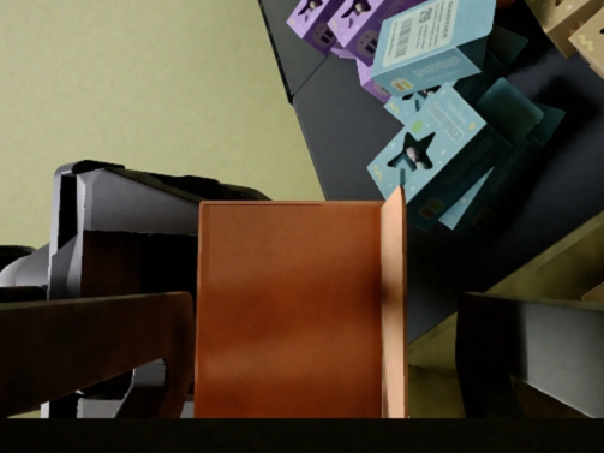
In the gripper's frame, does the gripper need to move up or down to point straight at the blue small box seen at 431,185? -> Down.
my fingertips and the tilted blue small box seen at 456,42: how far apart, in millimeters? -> 278 mm.
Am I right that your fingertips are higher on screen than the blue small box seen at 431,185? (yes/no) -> No.
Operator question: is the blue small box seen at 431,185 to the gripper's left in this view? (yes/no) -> No.
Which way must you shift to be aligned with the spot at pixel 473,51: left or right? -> Right.
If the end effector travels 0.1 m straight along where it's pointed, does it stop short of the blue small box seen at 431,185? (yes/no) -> Yes.
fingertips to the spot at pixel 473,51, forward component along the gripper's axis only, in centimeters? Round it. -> 27 cm.
